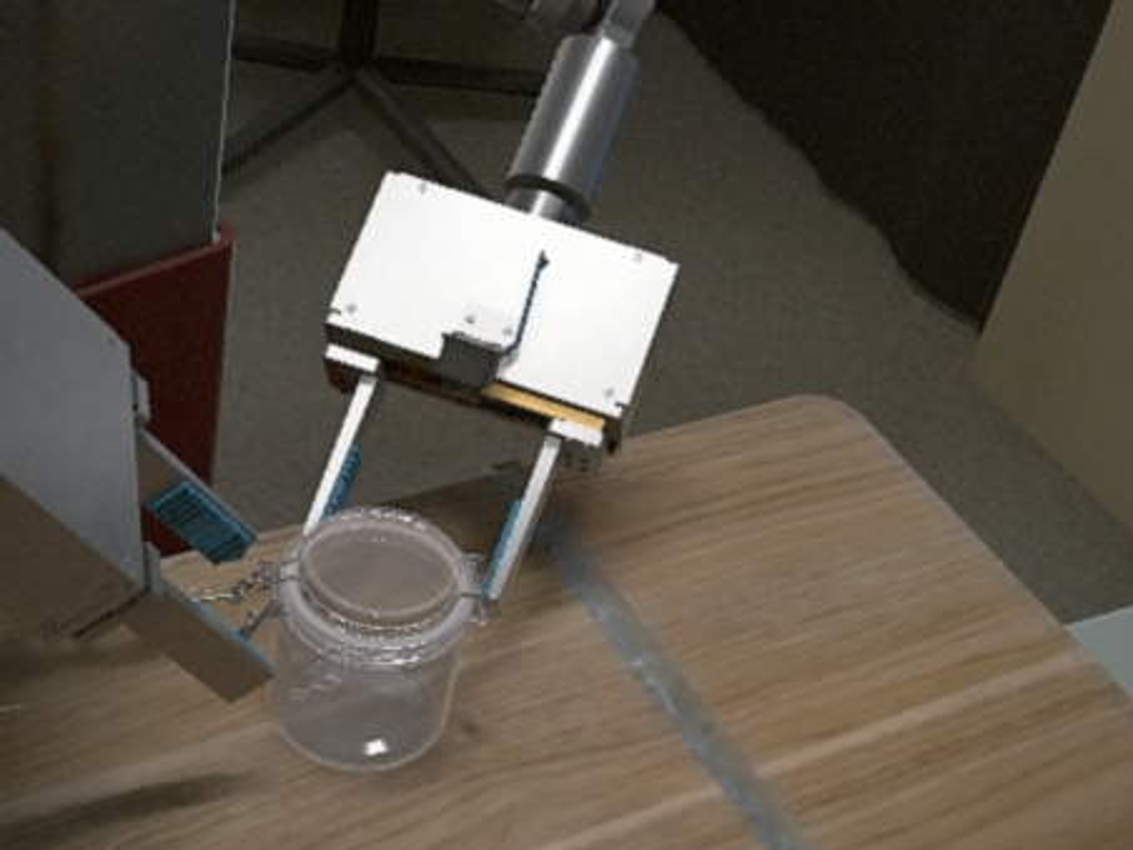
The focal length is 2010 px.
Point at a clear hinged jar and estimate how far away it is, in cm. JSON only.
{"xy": [349, 620], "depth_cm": 80.5}
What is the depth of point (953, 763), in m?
0.933
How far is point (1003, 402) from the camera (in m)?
2.661
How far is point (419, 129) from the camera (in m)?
2.675
